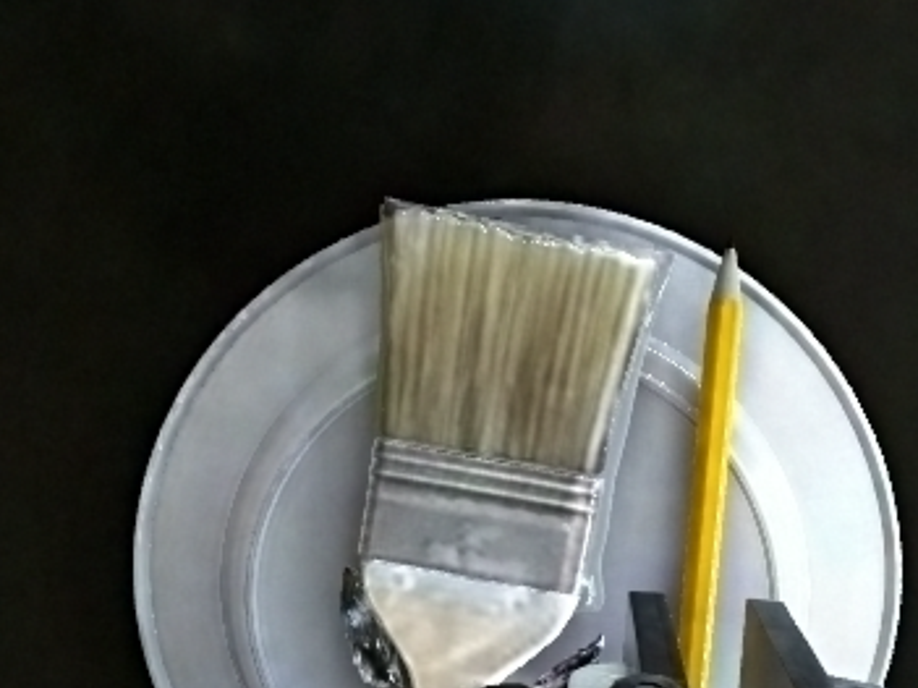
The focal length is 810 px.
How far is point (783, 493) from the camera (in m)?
0.190
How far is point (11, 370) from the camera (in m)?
0.199
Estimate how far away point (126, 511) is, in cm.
20.3
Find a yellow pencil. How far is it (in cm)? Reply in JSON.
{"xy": [717, 440], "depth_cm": 17.8}
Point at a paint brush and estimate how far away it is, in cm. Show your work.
Position in the image: (466, 304)
Edge pixels: (371, 458), (611, 505)
Size in the image = sqrt((611 - 371)**2 + (505 - 458)**2) = 245 px
True size ~ 5.2 cm
Distance from the camera = focal length * true size / size in the image = 810 * 5.2 / 245 = 17.2 cm
